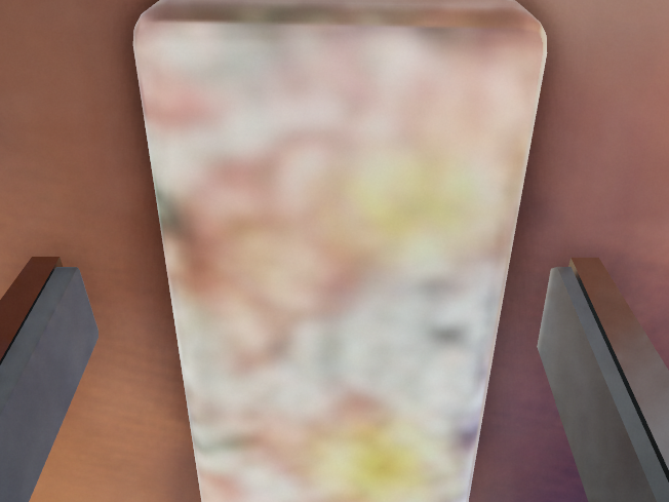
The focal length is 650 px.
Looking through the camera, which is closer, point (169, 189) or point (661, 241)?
point (169, 189)

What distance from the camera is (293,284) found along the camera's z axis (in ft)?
0.343

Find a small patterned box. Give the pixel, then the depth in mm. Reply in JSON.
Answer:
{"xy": [341, 255], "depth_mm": 101}

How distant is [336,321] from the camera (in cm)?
10.8

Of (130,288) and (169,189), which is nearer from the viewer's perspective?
(169,189)

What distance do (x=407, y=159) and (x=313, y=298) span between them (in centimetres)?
2.8

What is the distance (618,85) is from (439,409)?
64 millimetres

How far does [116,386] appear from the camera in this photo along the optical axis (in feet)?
0.470

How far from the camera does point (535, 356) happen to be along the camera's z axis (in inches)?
5.41

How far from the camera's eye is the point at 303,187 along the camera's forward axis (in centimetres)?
9.5

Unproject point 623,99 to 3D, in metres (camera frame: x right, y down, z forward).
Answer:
(0.048, -0.025, 0.108)

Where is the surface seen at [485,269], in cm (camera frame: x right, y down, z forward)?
(2.4, 0.3, 10.3)

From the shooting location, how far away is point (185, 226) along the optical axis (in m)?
0.099

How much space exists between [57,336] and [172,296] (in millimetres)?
23

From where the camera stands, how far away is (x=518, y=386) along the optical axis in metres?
0.142

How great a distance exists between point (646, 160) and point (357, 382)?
6.4cm

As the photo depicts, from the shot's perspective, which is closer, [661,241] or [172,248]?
[172,248]

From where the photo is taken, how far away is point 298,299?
10.6 cm
